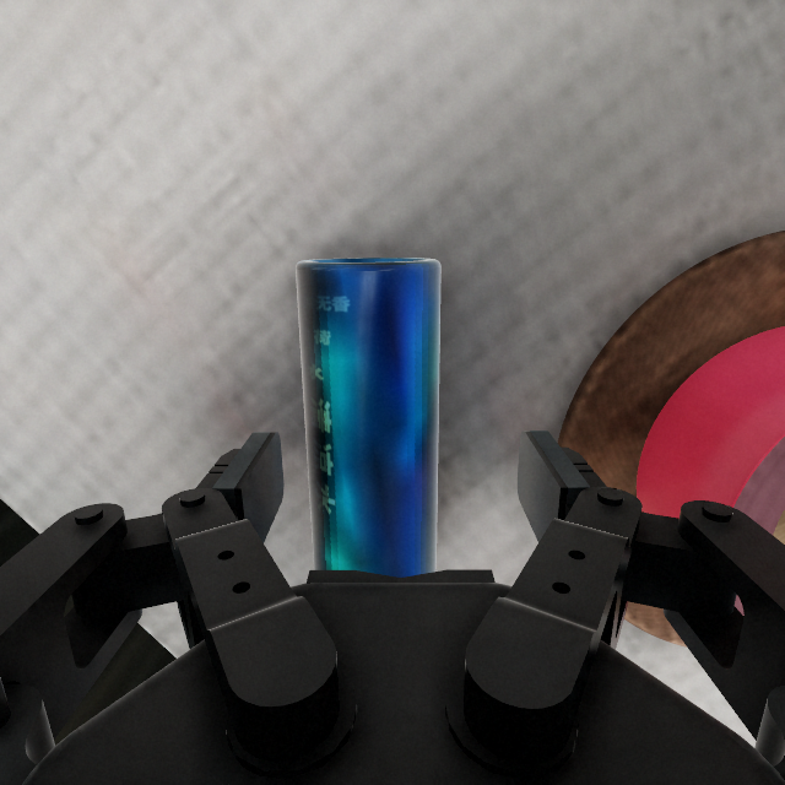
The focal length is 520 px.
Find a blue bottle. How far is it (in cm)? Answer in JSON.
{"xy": [359, 319], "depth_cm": 12.8}
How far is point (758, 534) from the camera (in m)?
0.094
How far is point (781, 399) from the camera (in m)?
0.132
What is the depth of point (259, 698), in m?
0.054
